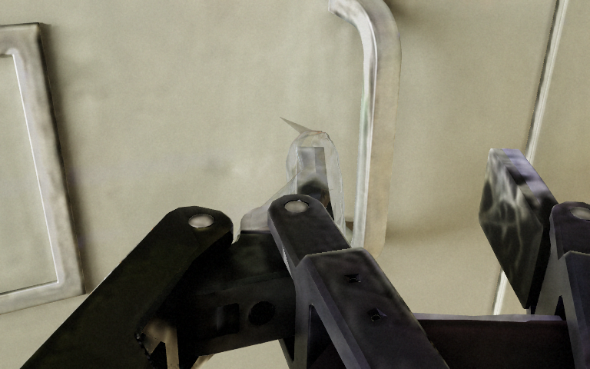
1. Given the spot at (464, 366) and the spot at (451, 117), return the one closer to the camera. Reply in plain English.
The spot at (464, 366) is closest.
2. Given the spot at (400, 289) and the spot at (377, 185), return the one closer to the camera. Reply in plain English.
The spot at (377, 185) is closest.
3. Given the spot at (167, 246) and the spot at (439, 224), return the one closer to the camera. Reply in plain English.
The spot at (167, 246) is closest.
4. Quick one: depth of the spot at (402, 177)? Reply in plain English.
Around 24.1 cm.
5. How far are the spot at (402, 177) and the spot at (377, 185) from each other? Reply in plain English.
Straight line: 4.8 cm.
